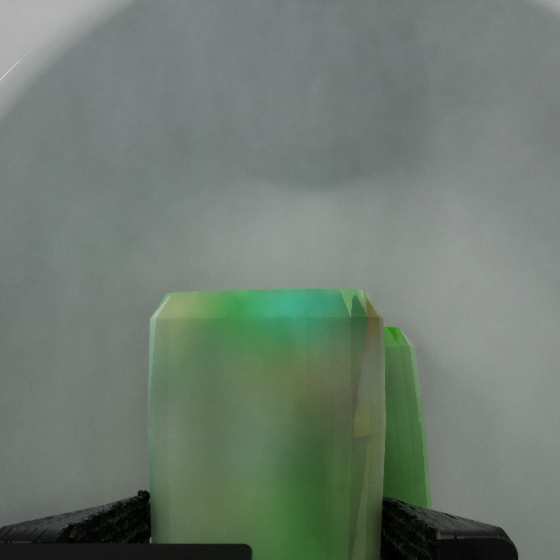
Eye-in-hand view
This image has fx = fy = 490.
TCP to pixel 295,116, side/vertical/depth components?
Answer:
0.01 m right, 0.17 m up and 0.05 m forward from the fingertips.
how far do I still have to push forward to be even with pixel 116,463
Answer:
0.02 m from the fingertips.
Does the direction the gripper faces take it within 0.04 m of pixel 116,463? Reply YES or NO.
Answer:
NO
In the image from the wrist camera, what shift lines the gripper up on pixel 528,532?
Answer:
Slide 0.13 m right and 0.03 m down.
